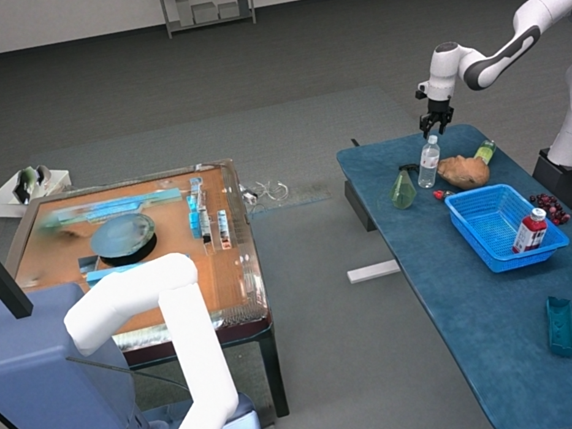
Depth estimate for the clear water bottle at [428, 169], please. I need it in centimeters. 173 cm
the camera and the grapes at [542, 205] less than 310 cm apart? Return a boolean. True
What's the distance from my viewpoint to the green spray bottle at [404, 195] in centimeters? 166 cm
